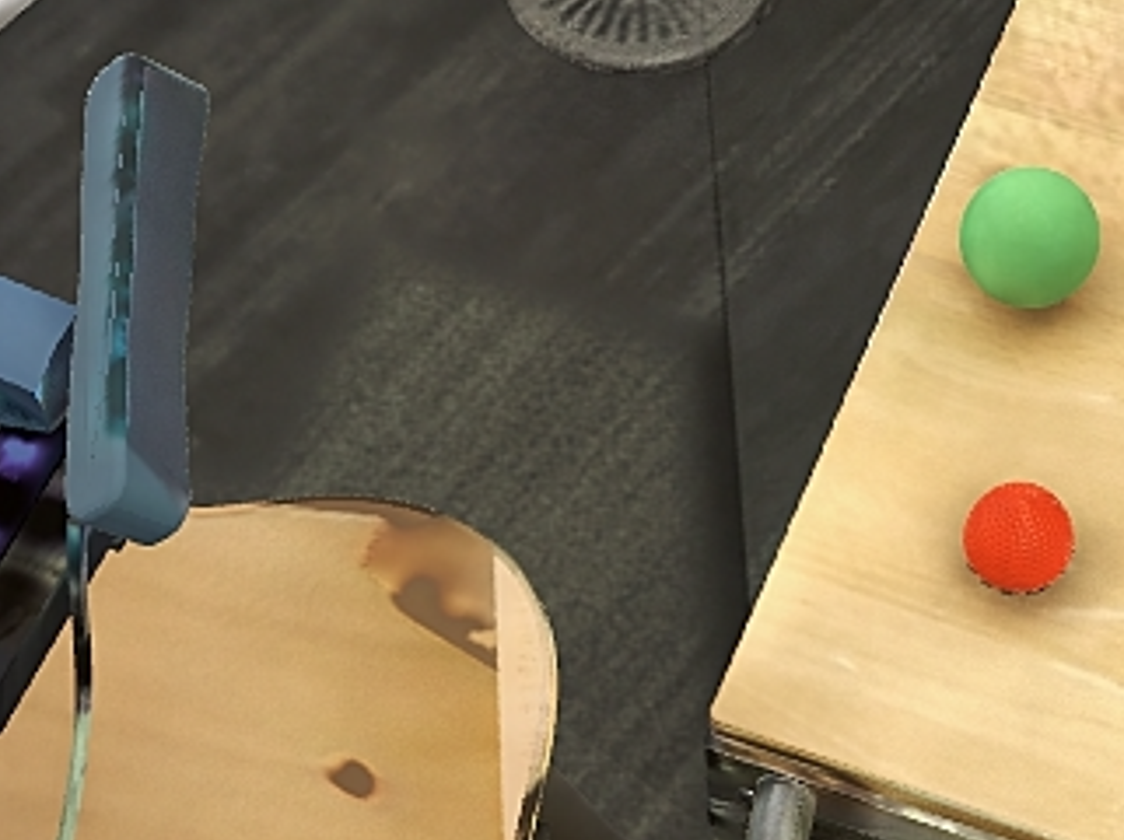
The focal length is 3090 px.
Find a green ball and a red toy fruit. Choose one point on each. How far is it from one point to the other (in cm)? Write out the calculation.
Green ball: at (1013, 253), depth: about 130.0 cm
Red toy fruit: at (1020, 558), depth: about 124.6 cm
Gap in the image plane: about 12.8 cm
Depth gap = 130.0 - 124.6 = 5.4 cm
Straight-line distance = sqrt(gap in the image plane^2 + depth gap^2) = sqrt(12.8^2 + 5.4^2) = 13.9 cm
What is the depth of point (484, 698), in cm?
132.9
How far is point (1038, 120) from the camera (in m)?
1.391
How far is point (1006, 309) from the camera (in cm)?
134.5
